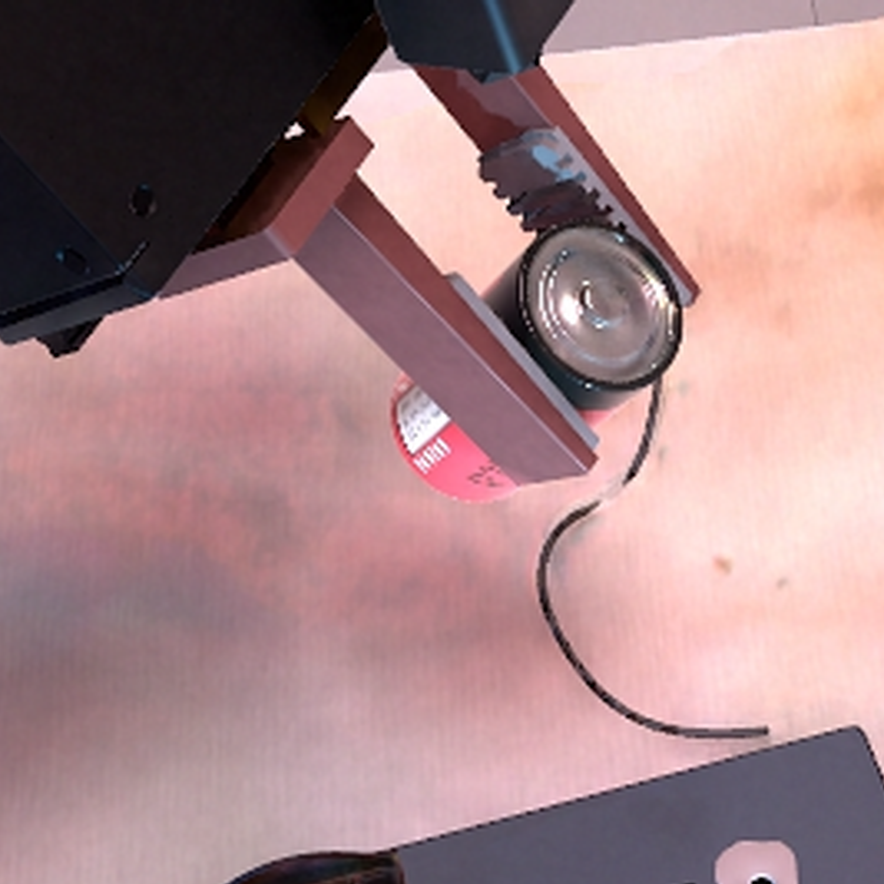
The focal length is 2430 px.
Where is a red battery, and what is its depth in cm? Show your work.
Position in the image: (600, 319)
Opposite edges: (535, 238), (656, 380)
Span in the image = √((656 - 535)² + (380 - 238)²) = 187 px
True span ≈ 3.1 cm
Distance from the camera = focal length · true span / span in the image = 2430 · 3.1 / 187 = 40.3 cm
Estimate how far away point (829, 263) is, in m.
0.537
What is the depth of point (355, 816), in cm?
46.8
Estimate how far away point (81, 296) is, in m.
0.351
